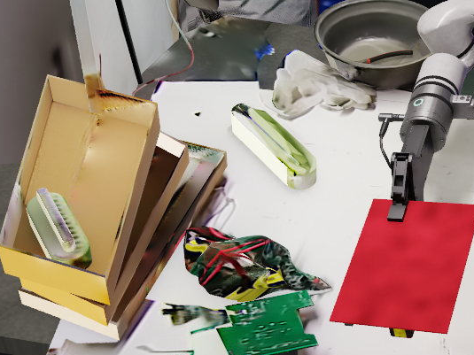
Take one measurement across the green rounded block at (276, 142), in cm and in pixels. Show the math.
True size ≈ 5.2 cm
Opposite edges: (260, 159), (287, 131)
Apparent size = √((287 - 260)² + (159 - 131)²) = 39 px
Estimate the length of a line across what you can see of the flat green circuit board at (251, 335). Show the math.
True size ≈ 9.2 cm
Opposite edges: (222, 341), (302, 326)
Apparent size = √((302 - 222)² + (341 - 326)²) = 81 px
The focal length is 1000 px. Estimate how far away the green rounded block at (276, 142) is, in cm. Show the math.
Depth = focal length · true size / apparent size = 1000 · 5.2 / 39 = 133.3 cm
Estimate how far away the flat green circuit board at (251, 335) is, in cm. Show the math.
Depth = focal length · true size / apparent size = 1000 · 9.2 / 81 = 113.6 cm
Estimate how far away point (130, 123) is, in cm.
130.8
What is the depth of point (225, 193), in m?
1.309
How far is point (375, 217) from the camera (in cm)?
112.3
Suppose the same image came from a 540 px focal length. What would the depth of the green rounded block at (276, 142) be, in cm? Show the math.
Depth = focal length · true size / apparent size = 540 · 5.2 / 39 = 72.0 cm
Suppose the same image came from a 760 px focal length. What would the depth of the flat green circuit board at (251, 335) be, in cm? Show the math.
Depth = focal length · true size / apparent size = 760 · 9.2 / 81 = 86.3 cm
